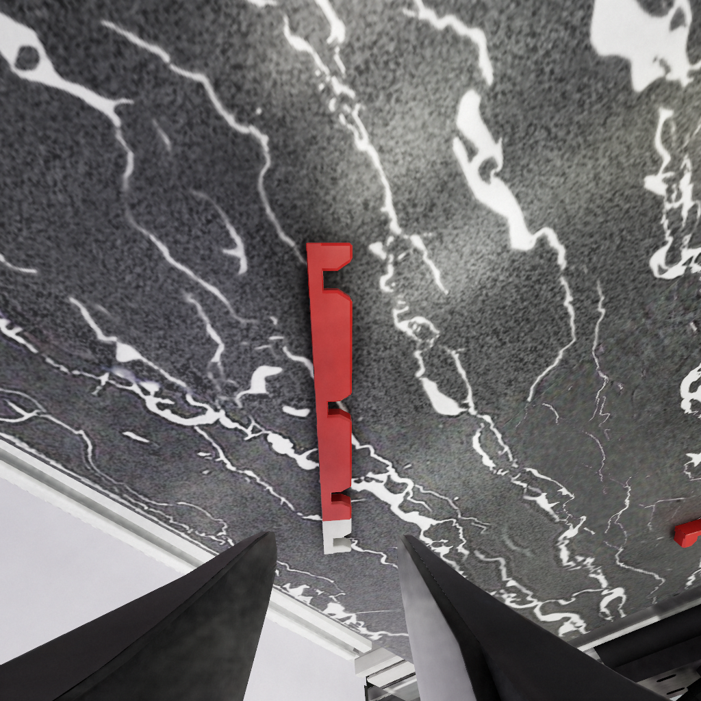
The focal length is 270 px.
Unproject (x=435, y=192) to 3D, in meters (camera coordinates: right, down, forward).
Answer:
(0.028, -0.052, 0.088)

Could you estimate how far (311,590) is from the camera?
170 millimetres

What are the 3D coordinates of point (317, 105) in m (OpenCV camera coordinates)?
(-0.009, -0.071, 0.078)

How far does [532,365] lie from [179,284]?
0.145 meters

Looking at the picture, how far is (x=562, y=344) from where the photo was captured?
11.5cm

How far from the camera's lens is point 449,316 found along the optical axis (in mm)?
106

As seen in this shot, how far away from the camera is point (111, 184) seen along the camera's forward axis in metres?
0.081

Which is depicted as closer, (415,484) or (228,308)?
(228,308)

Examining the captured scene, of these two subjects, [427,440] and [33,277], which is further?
[427,440]

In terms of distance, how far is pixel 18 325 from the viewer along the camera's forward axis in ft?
0.311

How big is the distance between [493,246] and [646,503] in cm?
19.4

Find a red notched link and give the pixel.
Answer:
[338, 357]

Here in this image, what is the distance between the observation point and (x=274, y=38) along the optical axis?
0.234 feet

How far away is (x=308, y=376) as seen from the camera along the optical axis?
111 millimetres

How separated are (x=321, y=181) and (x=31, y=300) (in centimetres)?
10.7

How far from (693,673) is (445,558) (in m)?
0.266

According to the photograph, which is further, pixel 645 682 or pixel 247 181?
pixel 645 682

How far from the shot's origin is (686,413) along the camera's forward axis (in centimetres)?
13.6
